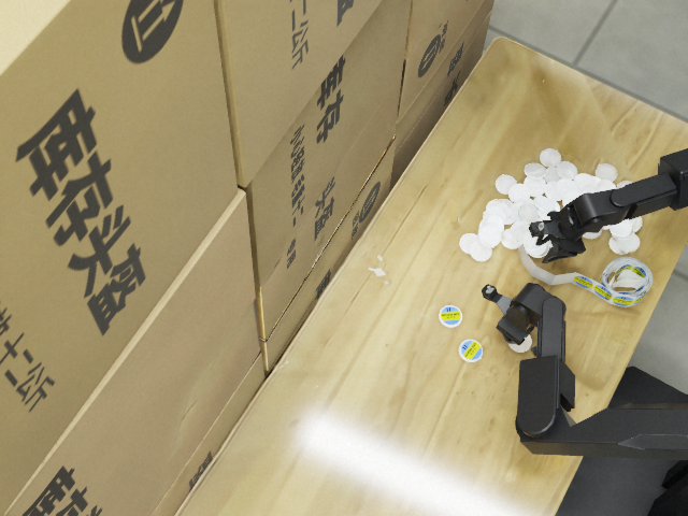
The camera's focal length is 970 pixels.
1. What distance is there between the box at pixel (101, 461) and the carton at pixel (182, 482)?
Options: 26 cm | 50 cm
50 cm
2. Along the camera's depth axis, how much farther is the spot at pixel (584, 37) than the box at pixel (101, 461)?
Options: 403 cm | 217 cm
217 cm
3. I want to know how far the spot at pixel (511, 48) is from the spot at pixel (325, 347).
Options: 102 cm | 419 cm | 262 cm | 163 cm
102 cm
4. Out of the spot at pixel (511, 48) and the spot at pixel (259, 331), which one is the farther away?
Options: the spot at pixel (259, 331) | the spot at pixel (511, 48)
the spot at pixel (511, 48)
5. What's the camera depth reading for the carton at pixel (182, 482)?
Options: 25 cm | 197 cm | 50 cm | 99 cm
197 cm
